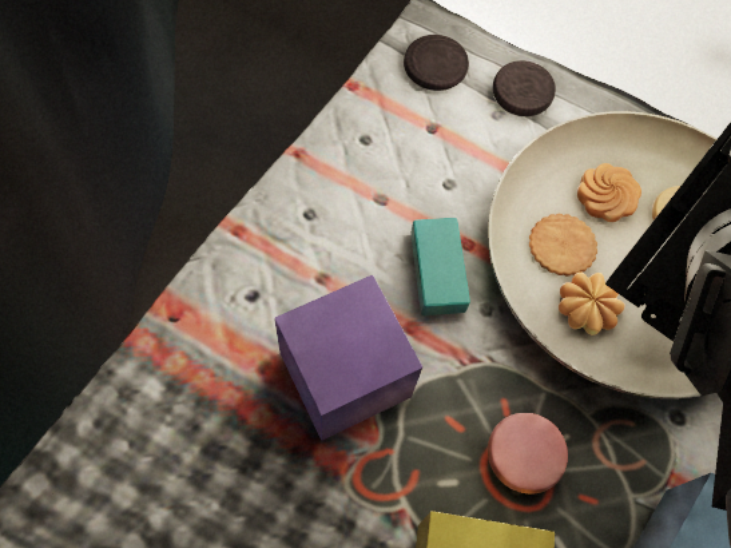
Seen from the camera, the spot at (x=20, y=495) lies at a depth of 44.3 centimeters.
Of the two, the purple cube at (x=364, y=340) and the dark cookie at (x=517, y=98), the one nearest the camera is the purple cube.
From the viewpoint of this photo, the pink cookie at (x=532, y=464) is 45.4 centimeters away.
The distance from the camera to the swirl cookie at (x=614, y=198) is 52.0 centimeters.
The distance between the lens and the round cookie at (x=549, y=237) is 51.5 centimeters.
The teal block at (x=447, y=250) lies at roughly 49.6 centimeters from the camera.
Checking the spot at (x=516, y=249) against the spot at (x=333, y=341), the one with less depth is the spot at (x=333, y=341).
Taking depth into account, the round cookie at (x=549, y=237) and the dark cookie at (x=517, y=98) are 10.7 centimeters apart.
